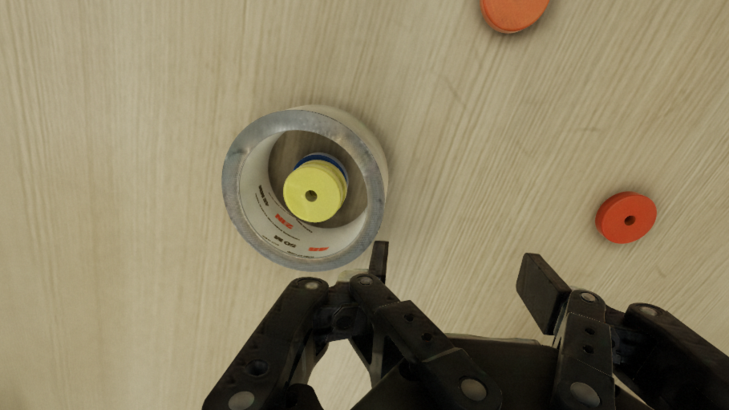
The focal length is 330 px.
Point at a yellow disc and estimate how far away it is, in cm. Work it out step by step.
Position in the image: (332, 200)
Edge pixels: (292, 171), (334, 214)
Size in the image = sqrt((334 - 292)^2 + (214 - 171)^2) = 60 px
Actual size ≈ 3.6 cm
Distance = focal length * actual size / size in the image = 330 * 3.6 / 60 = 19.8 cm
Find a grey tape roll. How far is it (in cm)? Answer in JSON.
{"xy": [285, 245], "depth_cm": 21.0}
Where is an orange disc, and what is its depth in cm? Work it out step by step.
Position in the image: (613, 217)
Edge pixels: (603, 202), (647, 231)
Size in the image = sqrt((647 - 603)^2 + (231 - 202)^2) = 53 px
Actual size ≈ 3.7 cm
Distance = focal length * actual size / size in the image = 330 * 3.7 / 53 = 23.0 cm
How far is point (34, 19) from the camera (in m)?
0.196
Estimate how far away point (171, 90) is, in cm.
21.1
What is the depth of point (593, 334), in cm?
9.5
